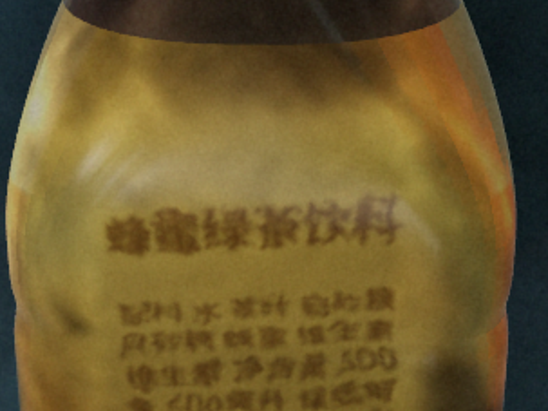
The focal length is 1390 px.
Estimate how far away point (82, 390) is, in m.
0.158
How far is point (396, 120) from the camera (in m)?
0.149
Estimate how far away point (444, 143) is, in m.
0.151
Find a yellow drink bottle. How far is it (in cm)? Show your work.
Pixel: (349, 174)
Edge pixels: (10, 169), (511, 169)
Size in pixels = 511 - 10 = 501 px
True size ≈ 5.6 cm
Depth = focal length · true size / size in pixels = 1390 · 5.6 / 501 = 15.5 cm
